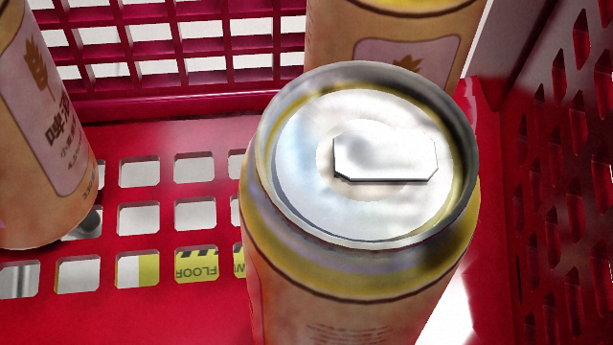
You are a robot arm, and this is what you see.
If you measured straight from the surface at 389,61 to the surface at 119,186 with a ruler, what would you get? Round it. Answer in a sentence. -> As the crow flies, the surface at 389,61 to the surface at 119,186 is 16cm.
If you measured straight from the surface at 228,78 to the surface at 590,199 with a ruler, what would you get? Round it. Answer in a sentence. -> As the crow flies, the surface at 228,78 to the surface at 590,199 is 18cm.
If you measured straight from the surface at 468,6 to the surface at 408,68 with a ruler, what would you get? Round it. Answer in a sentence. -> As the crow flies, the surface at 468,6 to the surface at 408,68 is 3cm.
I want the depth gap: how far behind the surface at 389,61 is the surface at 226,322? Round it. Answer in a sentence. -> Depth-wise, the surface at 226,322 exceeds the surface at 389,61 by 6cm.
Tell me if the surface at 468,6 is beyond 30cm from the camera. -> No.
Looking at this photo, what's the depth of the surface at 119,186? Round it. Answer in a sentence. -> The distance from the camera to the surface at 119,186 is 34cm.
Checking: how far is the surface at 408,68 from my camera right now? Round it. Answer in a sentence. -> From the lens, the surface at 408,68 is about 24cm away.
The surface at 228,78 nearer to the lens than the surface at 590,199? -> No.
